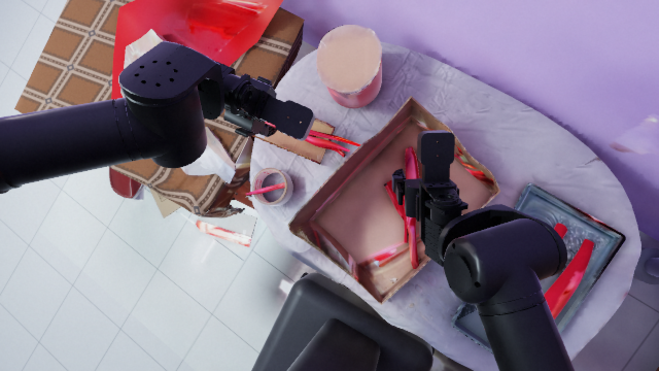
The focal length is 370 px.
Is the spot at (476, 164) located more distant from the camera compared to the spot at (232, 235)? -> Nope
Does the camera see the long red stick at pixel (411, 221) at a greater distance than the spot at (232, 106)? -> Yep
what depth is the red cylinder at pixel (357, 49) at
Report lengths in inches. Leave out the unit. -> 29.2
